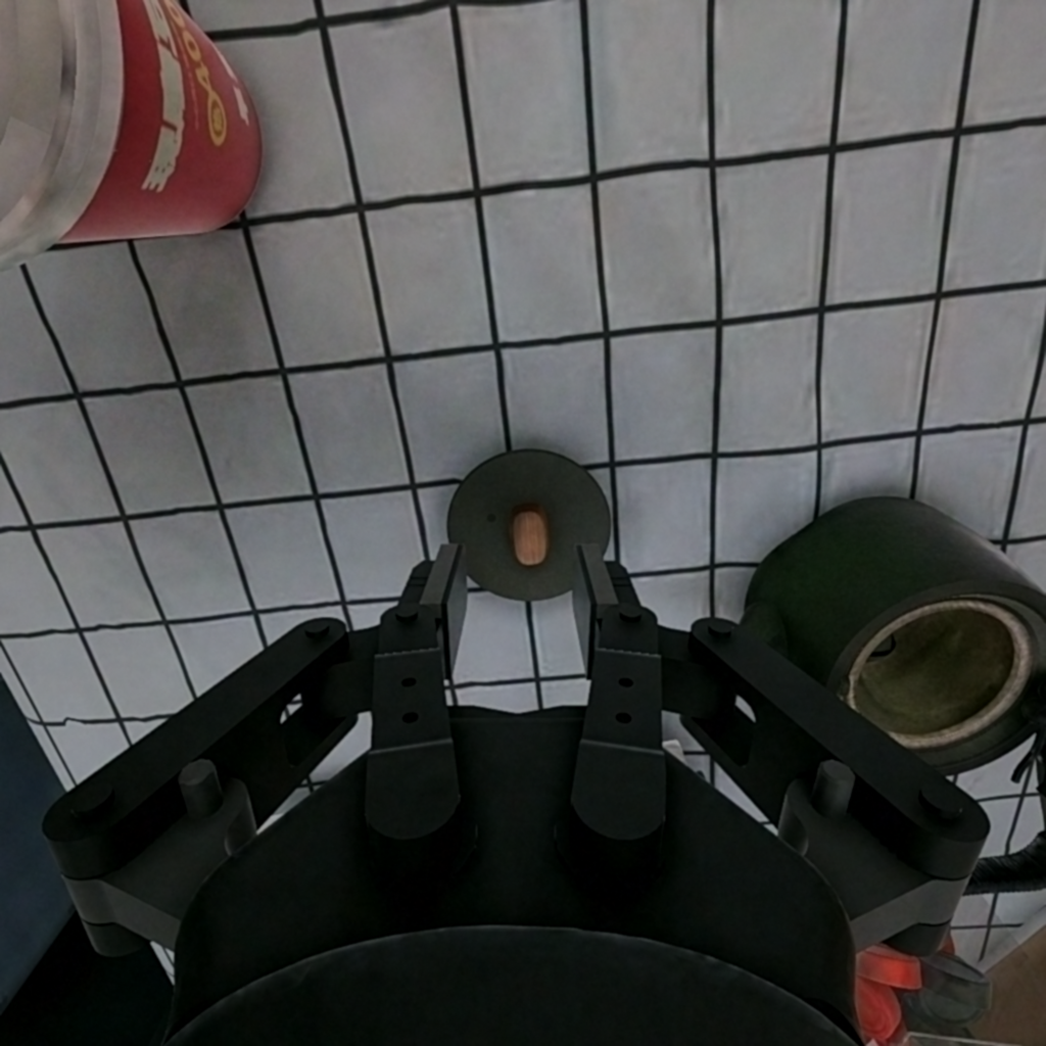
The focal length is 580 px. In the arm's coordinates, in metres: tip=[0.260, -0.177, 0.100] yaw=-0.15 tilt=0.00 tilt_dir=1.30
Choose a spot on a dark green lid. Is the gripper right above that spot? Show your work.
Dark green lid: pixel (522, 556)
Where the gripper would land: (520, 531)
Gap right in the image ≈ 0.001 m
Gap up in the image ≈ -0.010 m
Image right, in the arm's axes = (cos(yaw), sin(yaw)) = (cos(-0.15), sin(-0.15)) = (0.989, -0.149)
Image up, in the arm's axes = (-sin(yaw), cos(yaw)) = (0.149, 0.989)
Move = gap right · image right + gap up · image up = 0.001 · (0.989, -0.149) + (-0.010) · (0.149, 0.989) = (-0.001, -0.010) m
New position = tip + move = (0.260, -0.177) + (-0.001, -0.010) = (0.259, -0.187) m
Distance to move = √((-0.001)² + (-0.010)²) = 0.010 m
Lined up (within 0.02 m)? 0.010 < 0.02, so yes
